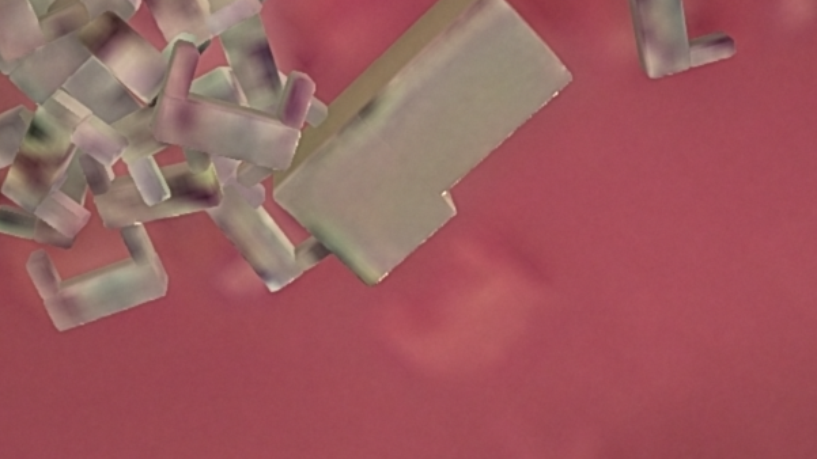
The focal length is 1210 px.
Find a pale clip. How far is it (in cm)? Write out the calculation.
Location: (263, 131)
Edge pixels: (161, 87), (301, 126)
Span in the image = √((301 - 161)² + (126 - 87)²) = 145 px
Real span ≈ 1.1 cm
Distance = focal length · real span / span in the image = 1210 · 1.1 / 145 = 9.2 cm
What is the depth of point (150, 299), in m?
0.11
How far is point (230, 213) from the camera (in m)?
0.11
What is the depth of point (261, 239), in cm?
10.9
